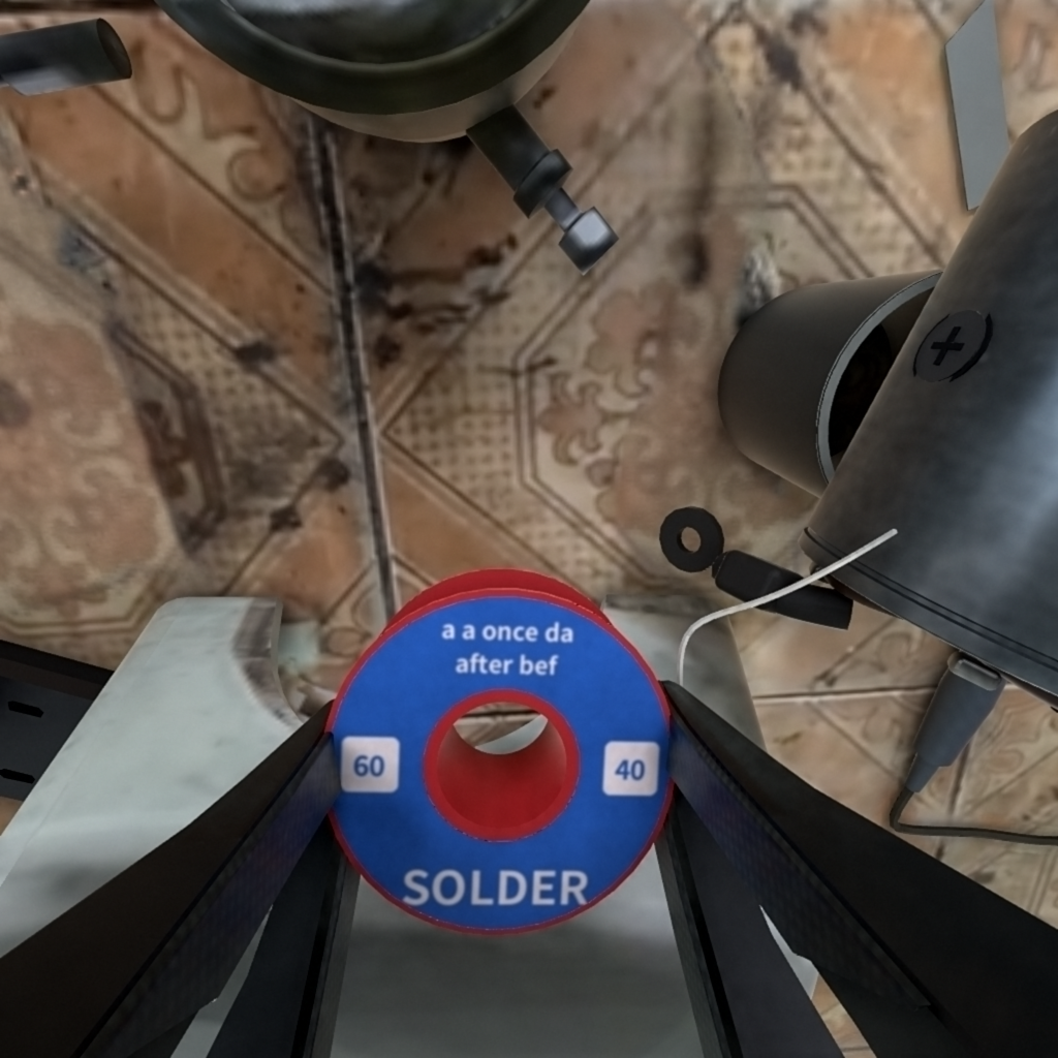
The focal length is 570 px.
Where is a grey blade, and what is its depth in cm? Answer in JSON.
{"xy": [978, 30], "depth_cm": 20.4}
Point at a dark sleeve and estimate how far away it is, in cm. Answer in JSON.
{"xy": [781, 389], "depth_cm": 18.8}
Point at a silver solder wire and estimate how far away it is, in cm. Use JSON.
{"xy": [703, 621], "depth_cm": 10.6}
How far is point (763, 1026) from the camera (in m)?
0.07
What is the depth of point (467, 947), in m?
0.14
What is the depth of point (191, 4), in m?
0.13
